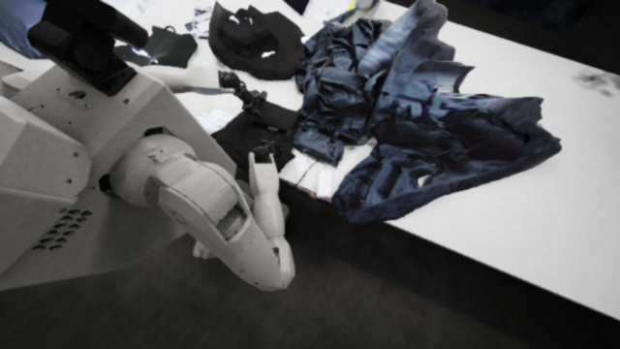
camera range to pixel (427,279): 1.62 metres
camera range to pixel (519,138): 1.08 metres
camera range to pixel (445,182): 1.04 metres
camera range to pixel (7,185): 0.21 metres
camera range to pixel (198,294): 1.52 metres
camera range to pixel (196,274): 1.56 metres
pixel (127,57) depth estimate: 1.22 metres
